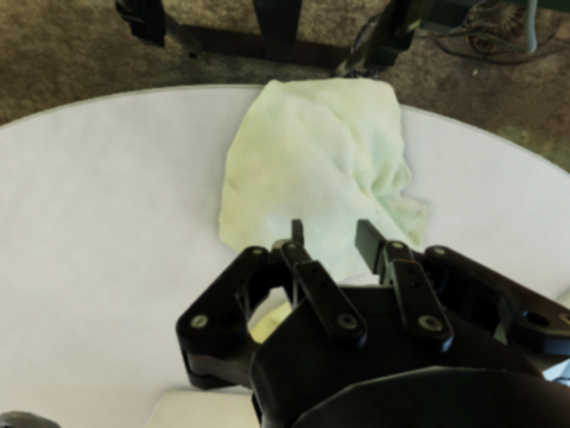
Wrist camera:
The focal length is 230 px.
* **camera depth of the cord at pixel [530, 13]:** 15.3 cm.
* **viewer distance to the spot at pixel [149, 6]:** 20.3 cm.
* **line length the spot at pixel [149, 6] to the cord at pixel [530, 13]:** 28.6 cm.
